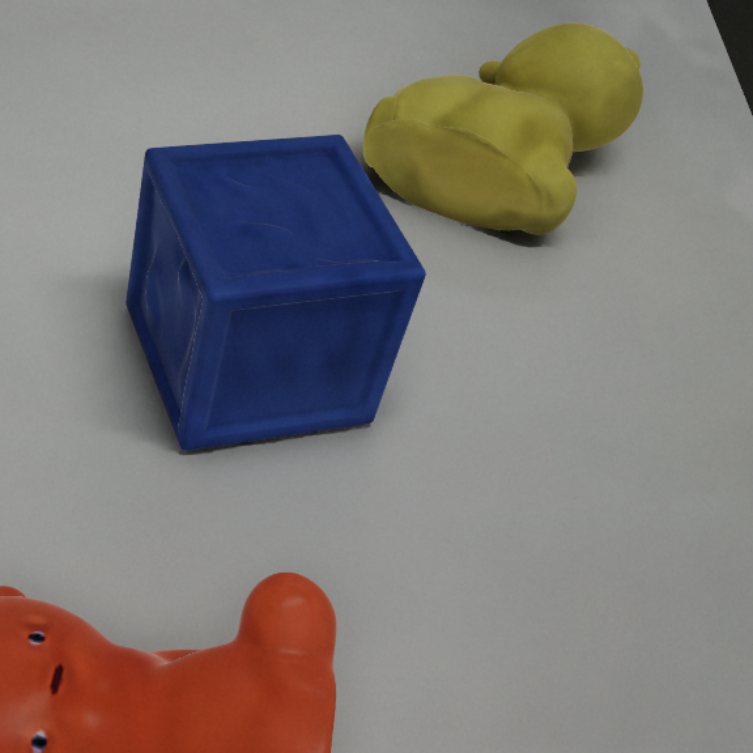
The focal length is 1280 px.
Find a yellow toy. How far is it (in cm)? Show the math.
Position in the image: (577, 93)
Opposite edges: (396, 192), (643, 91)
Span in pixels = √((643 − 396)² + (192 − 91)²) = 267 px
True span ≈ 8.5 cm
Distance from the camera = focal length × true span / span in pixels = 1280 × 8.5 / 267 = 40.7 cm
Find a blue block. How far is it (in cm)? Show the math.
Position in the image: (260, 328)
Opposite edges: (253, 140), (297, 433)
Span in pixels = √((297 − 253)² + (433 − 140)²) = 296 px
True span ≈ 7.4 cm
Distance from the camera = focal length × true span / span in pixels = 1280 × 7.4 / 296 = 32.0 cm
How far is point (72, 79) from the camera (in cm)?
42.1
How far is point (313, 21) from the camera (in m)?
0.464
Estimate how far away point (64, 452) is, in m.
0.316
